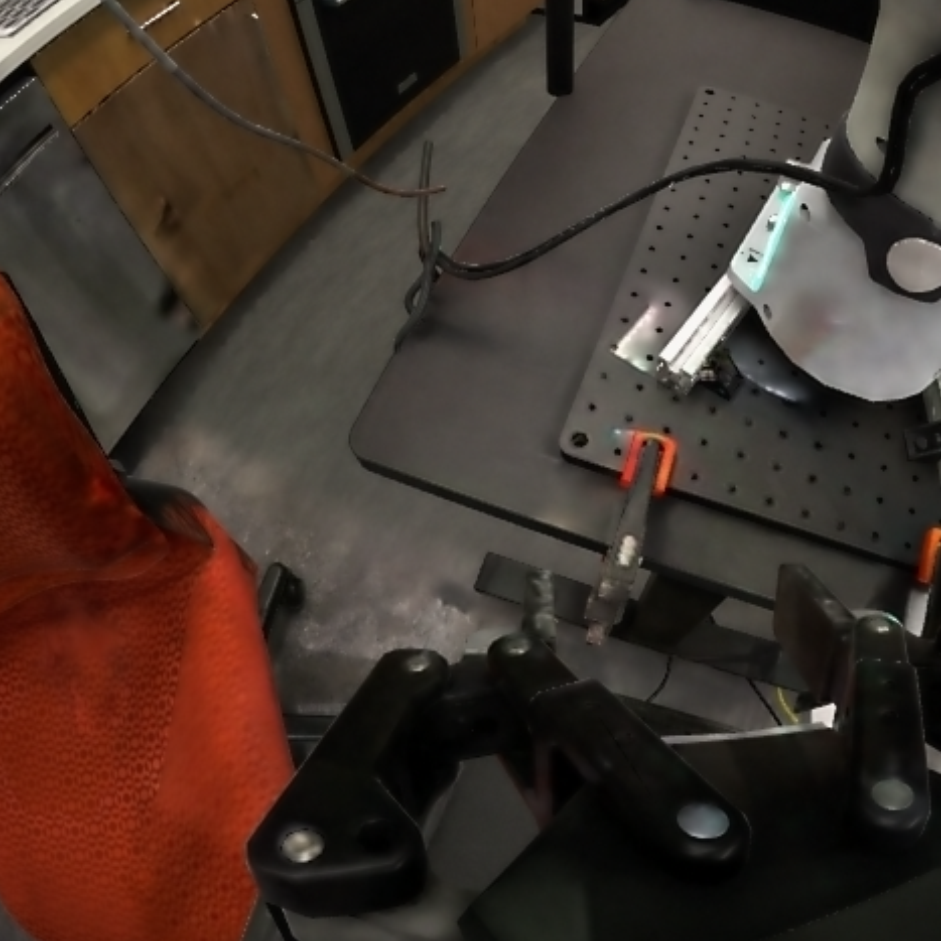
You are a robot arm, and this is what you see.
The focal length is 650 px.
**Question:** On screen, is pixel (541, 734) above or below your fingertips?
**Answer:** Below

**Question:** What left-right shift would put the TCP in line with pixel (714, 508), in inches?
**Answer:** Right: 2.9 inches

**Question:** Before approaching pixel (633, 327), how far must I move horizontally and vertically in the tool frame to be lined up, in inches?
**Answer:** Right: 1.2 inches and up: 2.3 inches

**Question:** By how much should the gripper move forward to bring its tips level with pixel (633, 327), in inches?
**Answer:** About 11.8 inches

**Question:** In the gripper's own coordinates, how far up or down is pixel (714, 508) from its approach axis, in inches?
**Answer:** Down: 2.0 inches

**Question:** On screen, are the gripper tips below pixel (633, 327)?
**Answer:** Yes

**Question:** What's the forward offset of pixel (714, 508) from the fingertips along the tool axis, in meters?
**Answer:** About 0.225 meters

